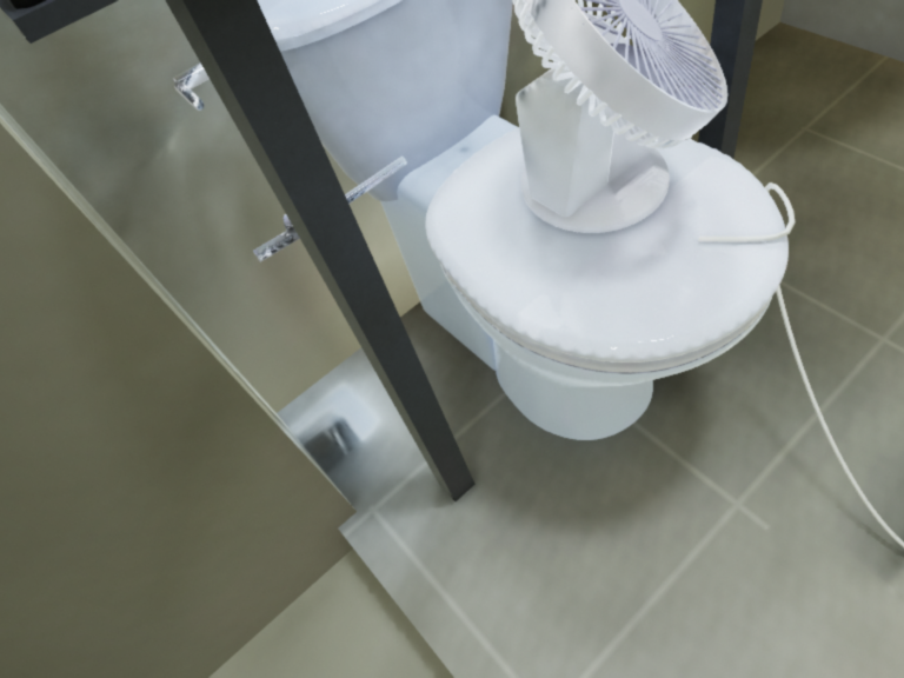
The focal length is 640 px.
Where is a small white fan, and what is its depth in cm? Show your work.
Location: (587, 153)
Edges: (517, 117), (719, 112)
Span in the image = sqrt((719 - 517)^2 + (117 - 112)^2) = 202 px
Actual span ≈ 20.1 cm
Depth = focal length * actual span / span in the image = 640 * 20.1 / 202 = 63.7 cm
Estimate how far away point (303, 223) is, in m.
0.53
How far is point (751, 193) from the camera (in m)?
0.73
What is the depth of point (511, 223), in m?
0.76
